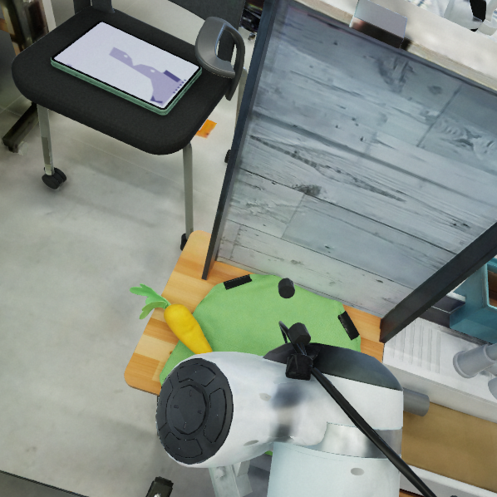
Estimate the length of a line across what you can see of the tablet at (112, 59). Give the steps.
True size ≈ 30.3 cm
Edges: (72, 41), (185, 92)
Size in pixels = √((185 - 72)² + (92 - 41)²) = 124 px
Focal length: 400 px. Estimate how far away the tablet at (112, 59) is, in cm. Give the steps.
Depth = focal length × true size / size in pixels = 400 × 30.3 / 124 = 97.7 cm
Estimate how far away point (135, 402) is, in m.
1.083
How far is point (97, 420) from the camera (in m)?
1.038
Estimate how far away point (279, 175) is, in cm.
52.0
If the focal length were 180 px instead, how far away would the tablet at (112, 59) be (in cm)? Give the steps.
Depth = focal length × true size / size in pixels = 180 × 30.3 / 124 = 44.0 cm
